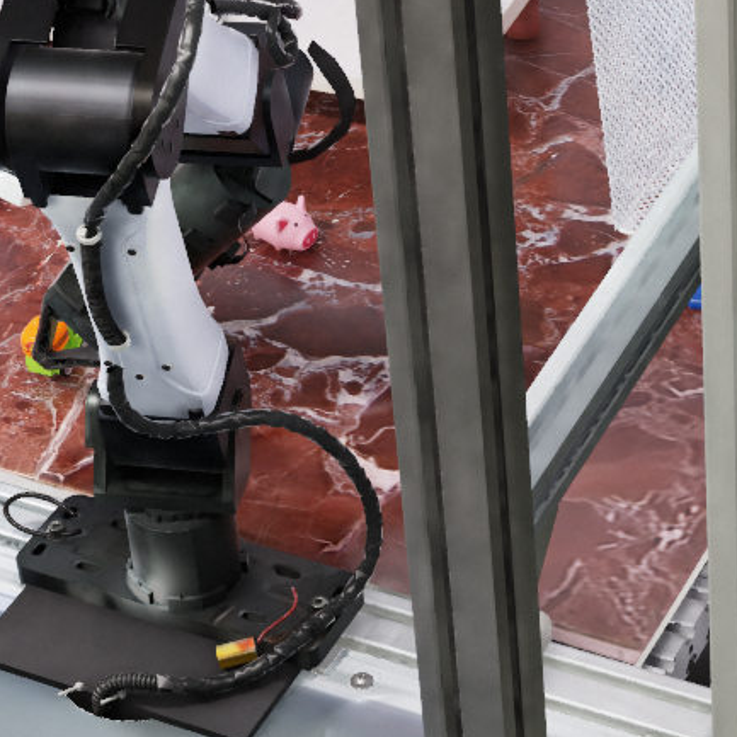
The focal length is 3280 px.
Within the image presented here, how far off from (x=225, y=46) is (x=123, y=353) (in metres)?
0.180

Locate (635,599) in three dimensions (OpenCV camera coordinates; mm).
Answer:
(153, 132, 1884)

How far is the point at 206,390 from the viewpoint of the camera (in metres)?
1.790

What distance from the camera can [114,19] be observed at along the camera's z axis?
65.98 inches

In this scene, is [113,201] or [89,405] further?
[89,405]

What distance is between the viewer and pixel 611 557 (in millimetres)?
1913

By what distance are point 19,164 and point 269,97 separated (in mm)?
259

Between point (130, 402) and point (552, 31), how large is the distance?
2.176ft

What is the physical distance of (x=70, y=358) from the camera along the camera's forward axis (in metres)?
2.010

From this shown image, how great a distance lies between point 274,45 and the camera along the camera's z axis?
183.1cm

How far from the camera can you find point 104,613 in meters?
1.893

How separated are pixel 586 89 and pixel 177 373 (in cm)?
61.0

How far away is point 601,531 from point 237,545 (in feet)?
0.715

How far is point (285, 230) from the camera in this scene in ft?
7.075

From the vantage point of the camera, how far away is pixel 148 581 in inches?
73.67

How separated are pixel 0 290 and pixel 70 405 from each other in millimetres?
138

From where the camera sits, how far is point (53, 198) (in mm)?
1658

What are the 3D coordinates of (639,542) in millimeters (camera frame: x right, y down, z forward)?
(158, 101, 1921)

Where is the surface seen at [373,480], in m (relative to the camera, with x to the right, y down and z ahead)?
(0.003, 0.068, 1.981)
